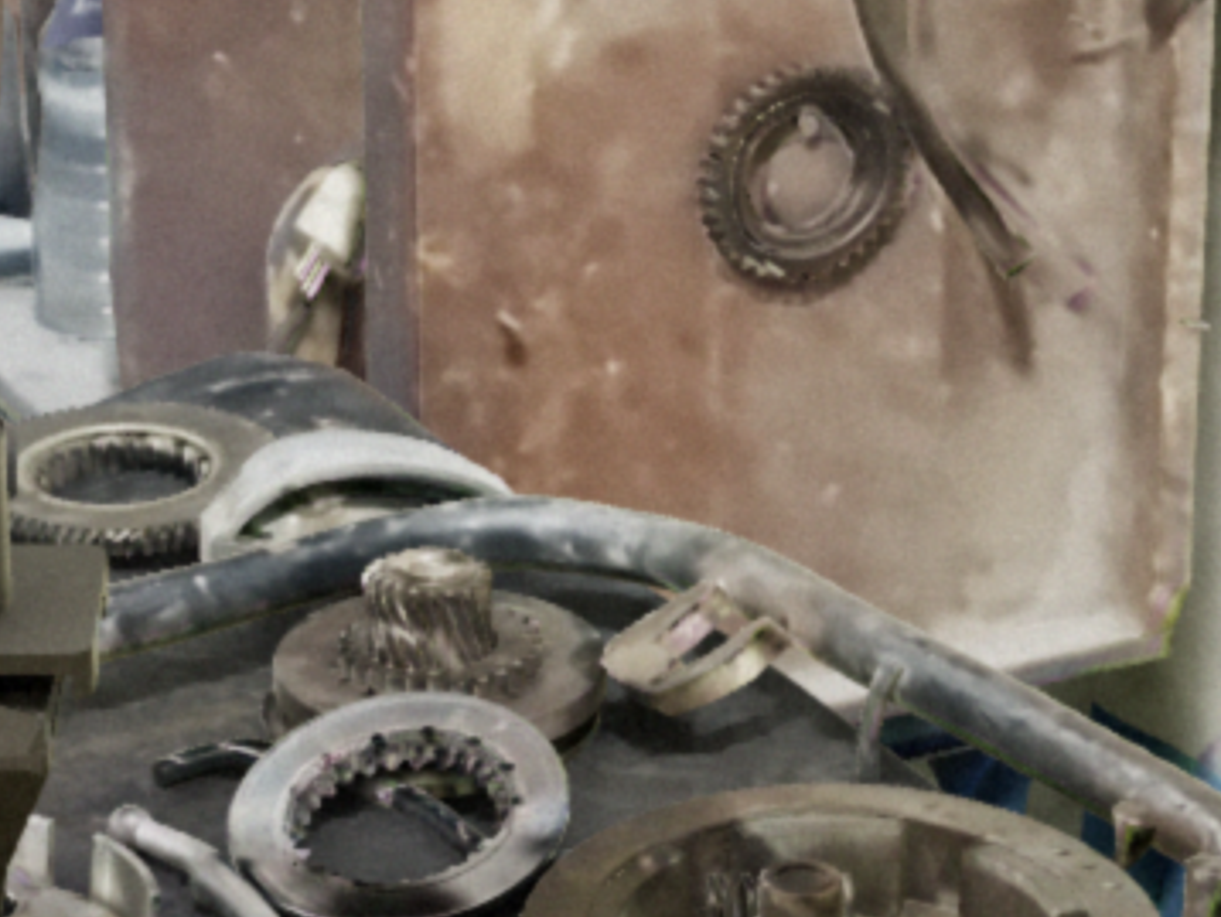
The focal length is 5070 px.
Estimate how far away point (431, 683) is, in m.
1.468
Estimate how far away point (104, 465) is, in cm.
168.8
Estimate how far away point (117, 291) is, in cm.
227.8
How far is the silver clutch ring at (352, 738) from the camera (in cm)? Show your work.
Physical size ≈ 9.6 cm
Edges: (229, 813), (569, 813)
Apparent size = 569 − 229 = 340 px
Depth = focal length × physical size / apparent size = 5070 × 9.6 / 340 = 143.2 cm
